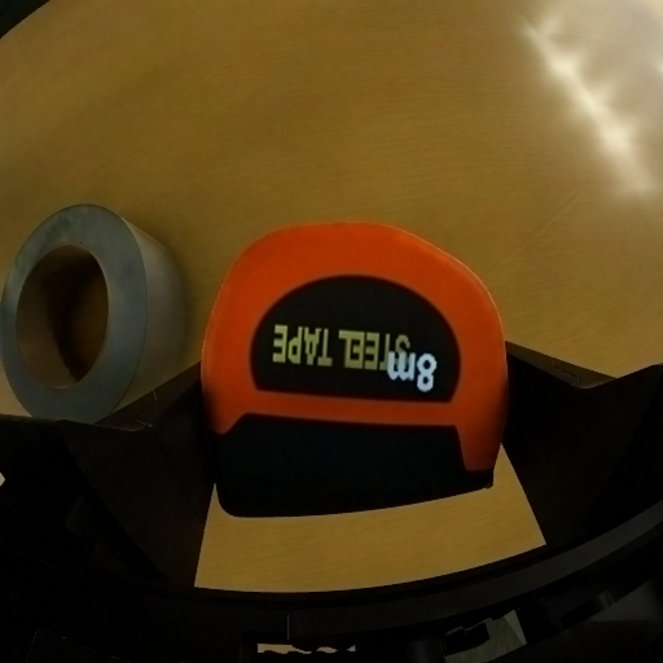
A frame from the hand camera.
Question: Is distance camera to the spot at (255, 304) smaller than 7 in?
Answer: Yes

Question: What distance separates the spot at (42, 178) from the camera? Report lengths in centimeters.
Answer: 19.0 cm or so.

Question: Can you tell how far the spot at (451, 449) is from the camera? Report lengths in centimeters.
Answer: Around 7.6 cm.

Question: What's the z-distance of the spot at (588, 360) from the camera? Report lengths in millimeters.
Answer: It's 190 mm away.

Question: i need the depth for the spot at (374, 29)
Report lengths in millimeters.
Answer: I'd say 201 mm.

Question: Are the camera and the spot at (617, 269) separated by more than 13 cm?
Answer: Yes

